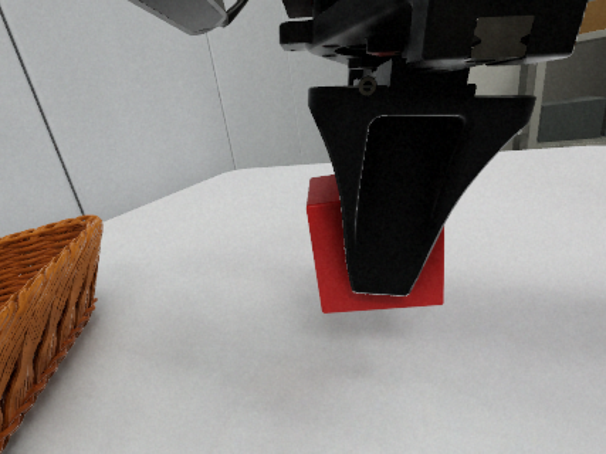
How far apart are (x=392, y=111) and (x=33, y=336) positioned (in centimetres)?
18.4

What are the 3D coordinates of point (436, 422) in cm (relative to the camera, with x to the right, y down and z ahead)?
(5.2, 7.7, 12.9)

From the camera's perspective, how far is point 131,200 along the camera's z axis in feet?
1.745

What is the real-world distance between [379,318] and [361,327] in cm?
1.3

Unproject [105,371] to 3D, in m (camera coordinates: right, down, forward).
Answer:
(-0.114, 0.083, 0.174)

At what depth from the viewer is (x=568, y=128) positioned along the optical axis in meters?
1.483

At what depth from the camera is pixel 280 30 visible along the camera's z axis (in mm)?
107

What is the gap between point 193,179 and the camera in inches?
26.21

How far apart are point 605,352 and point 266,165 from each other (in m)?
0.851

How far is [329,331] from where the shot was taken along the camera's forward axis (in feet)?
0.606

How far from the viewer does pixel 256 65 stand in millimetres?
865

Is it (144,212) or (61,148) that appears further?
(144,212)

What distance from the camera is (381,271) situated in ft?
0.376

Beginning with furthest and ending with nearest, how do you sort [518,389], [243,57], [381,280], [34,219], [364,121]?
[243,57] → [34,219] → [518,389] → [381,280] → [364,121]

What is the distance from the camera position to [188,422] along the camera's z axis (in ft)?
0.457

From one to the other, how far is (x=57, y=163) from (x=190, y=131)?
0.279 m

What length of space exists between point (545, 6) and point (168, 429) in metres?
0.177

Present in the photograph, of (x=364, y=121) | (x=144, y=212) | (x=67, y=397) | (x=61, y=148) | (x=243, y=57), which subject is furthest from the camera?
(x=243, y=57)

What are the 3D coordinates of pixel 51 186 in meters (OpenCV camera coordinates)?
(-0.354, -0.057, 0.419)

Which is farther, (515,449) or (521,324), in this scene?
(521,324)

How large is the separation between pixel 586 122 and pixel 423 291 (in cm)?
183.6

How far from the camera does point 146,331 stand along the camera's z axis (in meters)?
0.205

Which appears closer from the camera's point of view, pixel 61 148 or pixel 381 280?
pixel 381 280
